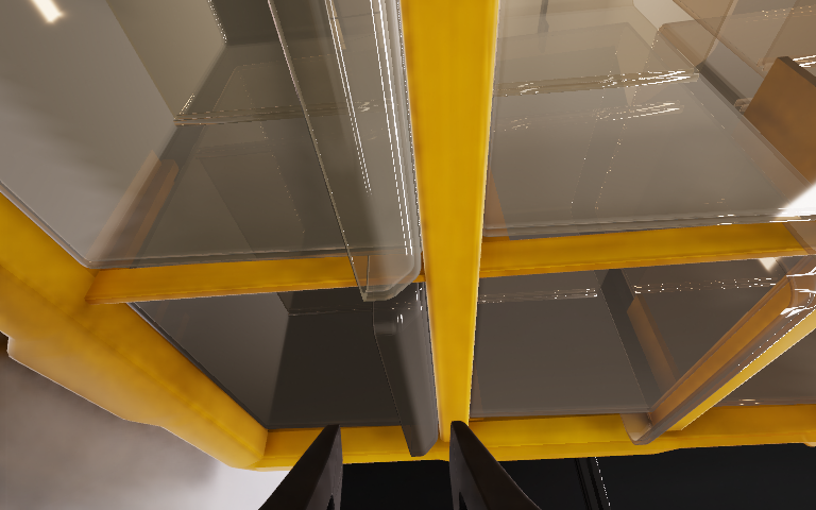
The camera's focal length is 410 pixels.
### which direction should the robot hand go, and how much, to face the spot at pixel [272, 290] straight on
left: 2.9 centimeters and up: 3.6 centimeters

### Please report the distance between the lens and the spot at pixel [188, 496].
17.4 centimeters

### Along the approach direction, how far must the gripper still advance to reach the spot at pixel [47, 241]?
1.0 centimeters

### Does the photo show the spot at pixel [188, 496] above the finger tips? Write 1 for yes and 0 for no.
0

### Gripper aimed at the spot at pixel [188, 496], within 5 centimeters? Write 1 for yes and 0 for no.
0

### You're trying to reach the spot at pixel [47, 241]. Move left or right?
left

